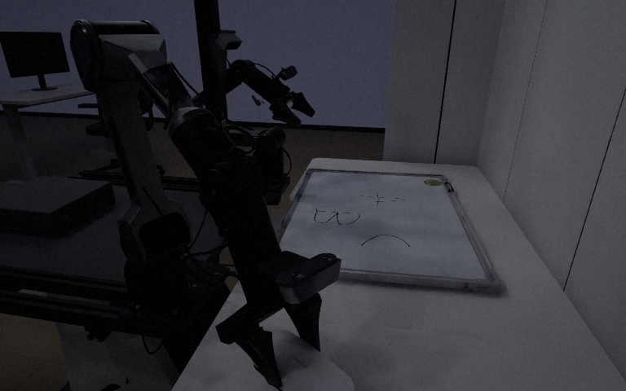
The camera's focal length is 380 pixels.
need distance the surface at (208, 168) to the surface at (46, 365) Best guess: 1587 mm.
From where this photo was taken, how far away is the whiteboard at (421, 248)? Somewhere near 803 mm.
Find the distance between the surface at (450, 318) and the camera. About 625 mm from the camera.
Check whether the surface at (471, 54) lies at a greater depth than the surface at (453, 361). Yes.
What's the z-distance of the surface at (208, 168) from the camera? Estimated at 423 mm.
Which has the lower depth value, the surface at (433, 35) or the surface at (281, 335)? The surface at (281, 335) is nearer.
